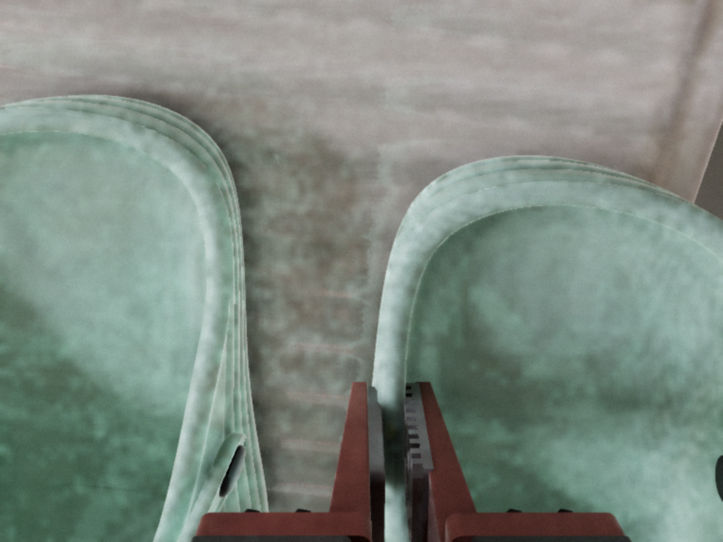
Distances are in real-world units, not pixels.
The straight-line distance between the point at (473,326) and the point at (508,25) is 7.7 centimetres.
The z-distance from the camera to the point at (376,268) is 23.3 centimetres.
The distance between the lens and the point at (473,326) is 19.6 centimetres.
